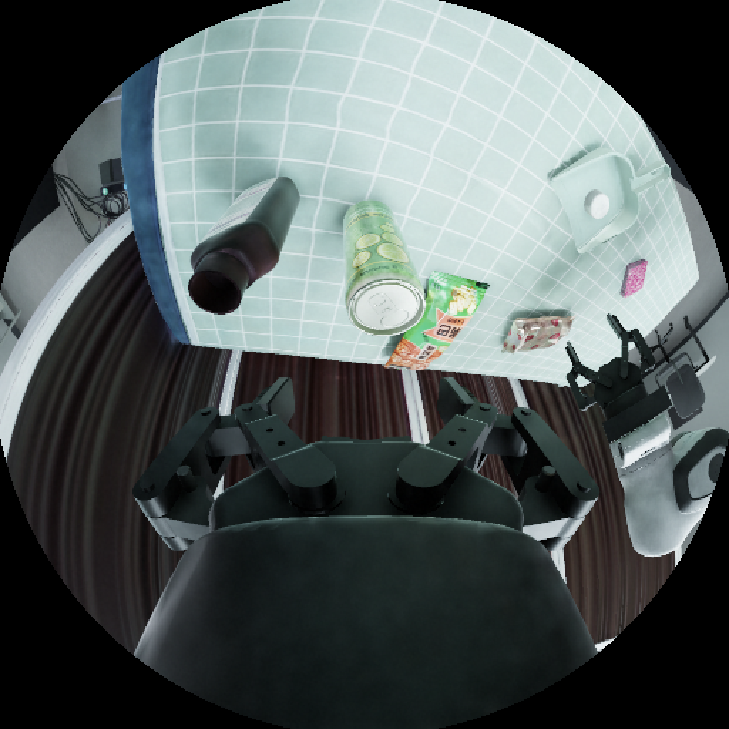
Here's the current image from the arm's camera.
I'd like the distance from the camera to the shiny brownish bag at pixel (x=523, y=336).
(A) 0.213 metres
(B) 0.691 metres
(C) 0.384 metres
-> C
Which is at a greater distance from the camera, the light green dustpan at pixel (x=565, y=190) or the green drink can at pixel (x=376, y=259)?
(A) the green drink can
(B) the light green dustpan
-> B
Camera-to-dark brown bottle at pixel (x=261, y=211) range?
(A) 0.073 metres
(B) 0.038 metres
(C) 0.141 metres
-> C
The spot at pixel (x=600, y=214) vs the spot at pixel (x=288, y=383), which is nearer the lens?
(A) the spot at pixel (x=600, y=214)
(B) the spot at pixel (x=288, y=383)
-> B
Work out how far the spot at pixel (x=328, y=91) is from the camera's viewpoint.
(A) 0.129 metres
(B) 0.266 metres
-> A
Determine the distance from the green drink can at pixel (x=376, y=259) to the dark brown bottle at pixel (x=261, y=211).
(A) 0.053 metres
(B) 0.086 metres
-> B
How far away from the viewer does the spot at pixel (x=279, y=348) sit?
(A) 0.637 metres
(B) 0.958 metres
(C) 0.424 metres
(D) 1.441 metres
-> C
